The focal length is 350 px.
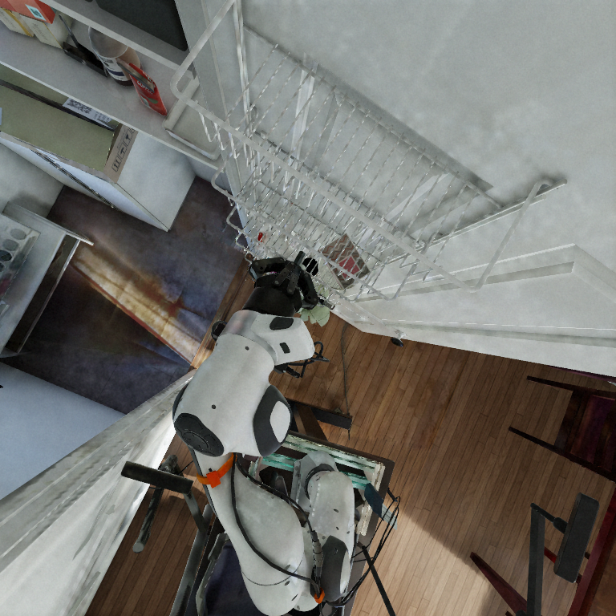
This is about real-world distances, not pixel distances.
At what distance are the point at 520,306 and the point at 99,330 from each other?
84.48 inches

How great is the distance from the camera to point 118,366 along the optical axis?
6.728 feet

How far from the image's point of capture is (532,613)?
83.5 centimetres

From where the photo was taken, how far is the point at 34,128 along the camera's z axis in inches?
46.84

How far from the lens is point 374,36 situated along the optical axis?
27.1cm

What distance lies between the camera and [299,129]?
18.28 inches

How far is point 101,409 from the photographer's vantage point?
1.970m

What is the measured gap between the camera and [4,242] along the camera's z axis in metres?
1.688

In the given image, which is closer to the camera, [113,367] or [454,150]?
[454,150]

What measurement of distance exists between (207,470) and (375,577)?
1017 millimetres

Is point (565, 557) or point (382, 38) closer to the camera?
point (382, 38)

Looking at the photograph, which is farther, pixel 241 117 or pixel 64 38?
pixel 64 38

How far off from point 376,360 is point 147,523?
61.23 inches

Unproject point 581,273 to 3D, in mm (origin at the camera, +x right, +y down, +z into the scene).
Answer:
(312, -39, 402)

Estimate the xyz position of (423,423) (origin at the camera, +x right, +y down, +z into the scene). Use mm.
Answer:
(736, 741, 2259)

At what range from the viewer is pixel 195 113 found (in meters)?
0.943

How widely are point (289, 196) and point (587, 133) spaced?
21.37 inches

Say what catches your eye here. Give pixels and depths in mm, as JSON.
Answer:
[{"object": "chair", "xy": [597, 453], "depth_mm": 1739}, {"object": "red coffee bag", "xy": [143, 82], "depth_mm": 801}]
